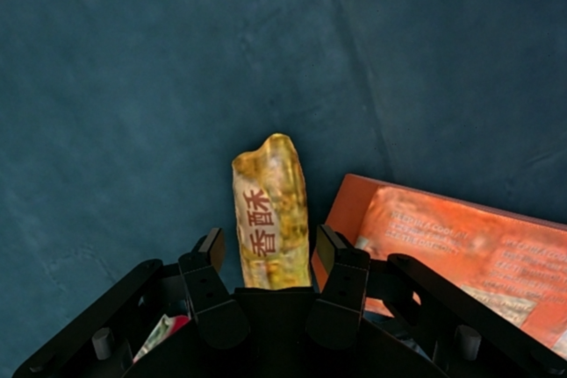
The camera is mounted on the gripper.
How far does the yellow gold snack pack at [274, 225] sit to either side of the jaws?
0.3 cm right
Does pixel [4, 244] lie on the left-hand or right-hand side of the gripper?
left
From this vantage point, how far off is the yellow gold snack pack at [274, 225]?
about 15.4 cm
